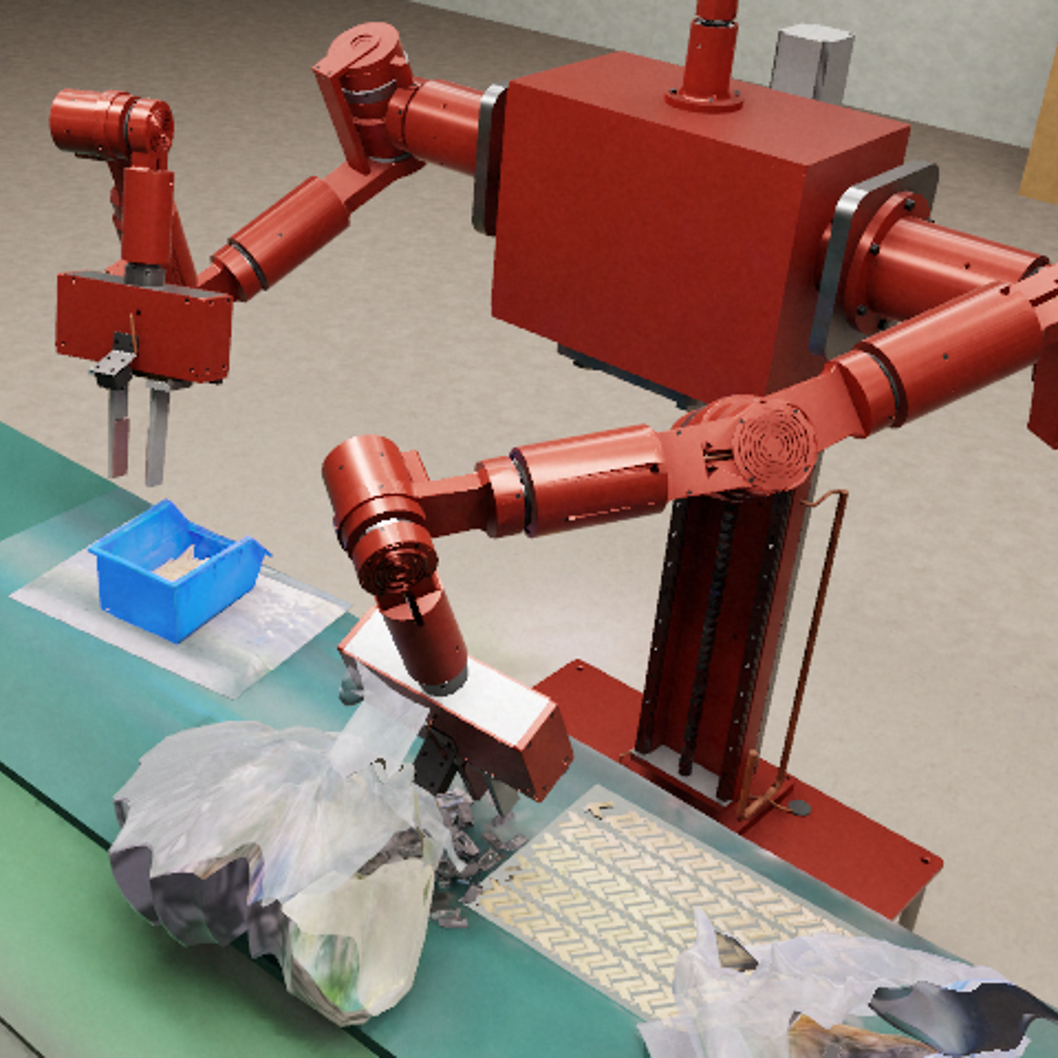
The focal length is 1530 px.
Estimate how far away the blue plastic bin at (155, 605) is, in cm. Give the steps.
Physical size ~ 13.6 cm
Opposite edges: (101, 540), (235, 601)
Apparent size = sqrt((235 - 101)**2 + (601 - 540)**2) = 147 px
Depth = focal length * physical size / apparent size = 1530 * 13.6 / 147 = 141.6 cm
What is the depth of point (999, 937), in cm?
208.8
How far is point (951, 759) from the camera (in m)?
2.409
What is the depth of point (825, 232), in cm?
124.7
